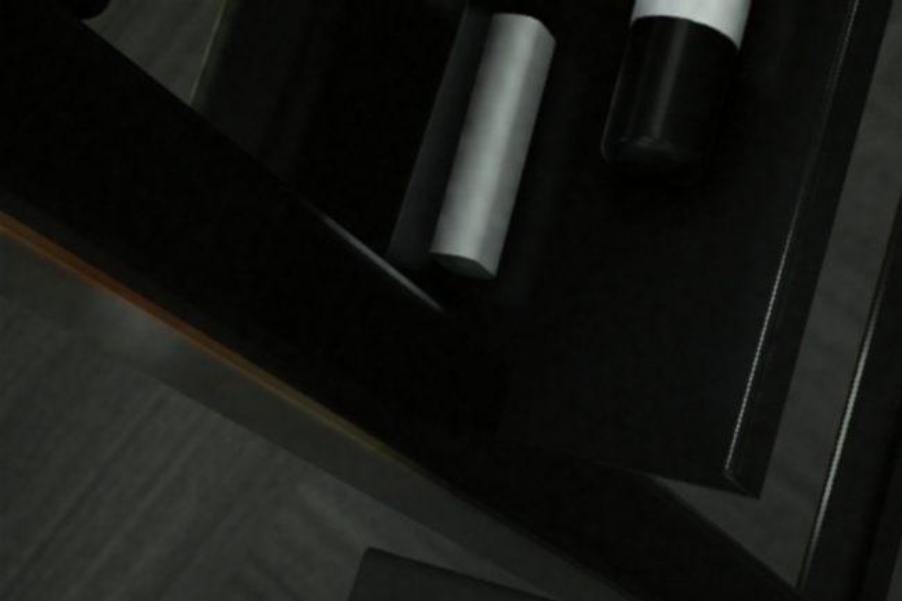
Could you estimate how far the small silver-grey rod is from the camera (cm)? around 35.9 centimetres
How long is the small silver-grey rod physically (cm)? around 4.4 centimetres
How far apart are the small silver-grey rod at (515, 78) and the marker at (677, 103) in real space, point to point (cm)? around 3.2 centimetres
